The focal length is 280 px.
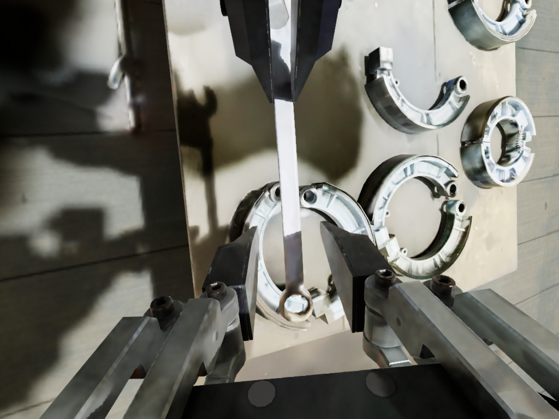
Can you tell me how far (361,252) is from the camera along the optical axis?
0.301 feet

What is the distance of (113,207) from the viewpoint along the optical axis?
1.327ft

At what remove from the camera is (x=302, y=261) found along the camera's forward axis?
0.433 ft

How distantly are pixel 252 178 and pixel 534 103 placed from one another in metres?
0.979

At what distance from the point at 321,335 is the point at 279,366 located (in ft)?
1.043

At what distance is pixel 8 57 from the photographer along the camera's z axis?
349 millimetres

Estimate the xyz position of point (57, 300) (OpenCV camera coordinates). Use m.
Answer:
(-0.307, 0.127, 0.385)

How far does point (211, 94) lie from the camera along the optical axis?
8.46 inches

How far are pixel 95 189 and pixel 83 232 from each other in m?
0.063

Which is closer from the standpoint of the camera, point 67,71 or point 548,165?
point 67,71

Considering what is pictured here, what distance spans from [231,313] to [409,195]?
28.3cm

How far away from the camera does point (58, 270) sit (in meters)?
0.383

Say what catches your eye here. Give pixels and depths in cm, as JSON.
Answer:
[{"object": "silver combination wrench", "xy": [288, 176], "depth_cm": 12.7}, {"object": "brake shoe", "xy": [391, 107], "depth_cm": 26.4}]

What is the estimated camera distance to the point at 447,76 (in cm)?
31.5

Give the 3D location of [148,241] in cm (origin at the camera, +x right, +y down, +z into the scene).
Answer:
(-20.0, 5.0, 42.6)

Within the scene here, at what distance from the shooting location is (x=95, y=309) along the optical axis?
0.404 m

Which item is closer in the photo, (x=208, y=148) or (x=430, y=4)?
(x=208, y=148)

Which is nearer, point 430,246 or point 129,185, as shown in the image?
point 430,246
